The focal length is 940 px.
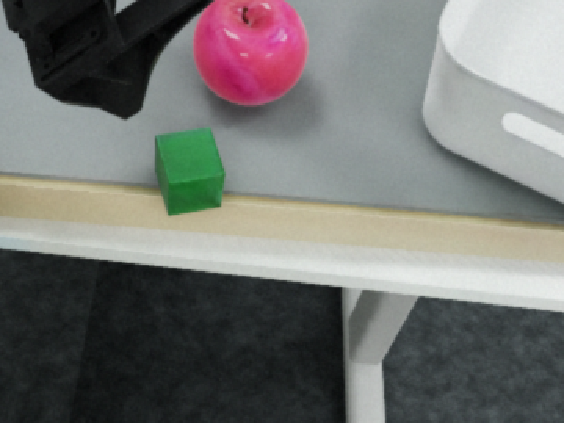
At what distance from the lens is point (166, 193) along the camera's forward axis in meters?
0.615

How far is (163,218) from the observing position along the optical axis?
664 millimetres

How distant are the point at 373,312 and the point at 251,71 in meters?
0.697

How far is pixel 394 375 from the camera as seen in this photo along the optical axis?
57.48 inches

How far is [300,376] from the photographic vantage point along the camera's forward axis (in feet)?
4.708

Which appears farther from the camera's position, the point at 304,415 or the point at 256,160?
the point at 304,415

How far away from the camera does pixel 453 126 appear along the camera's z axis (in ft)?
2.183

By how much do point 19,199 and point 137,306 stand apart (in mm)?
830

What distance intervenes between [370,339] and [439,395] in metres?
0.194

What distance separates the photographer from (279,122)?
0.689 m

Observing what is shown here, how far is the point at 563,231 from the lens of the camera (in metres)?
0.676

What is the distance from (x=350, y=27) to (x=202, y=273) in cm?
81.4

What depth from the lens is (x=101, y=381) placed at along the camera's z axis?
1.383 metres

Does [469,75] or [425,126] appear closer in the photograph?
[469,75]

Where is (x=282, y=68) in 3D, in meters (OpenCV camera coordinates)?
(0.000, -0.098, 0.648)

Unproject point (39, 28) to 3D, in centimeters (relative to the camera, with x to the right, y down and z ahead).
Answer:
(-11.8, -8.9, 45.8)

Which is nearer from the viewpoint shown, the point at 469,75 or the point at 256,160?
the point at 469,75
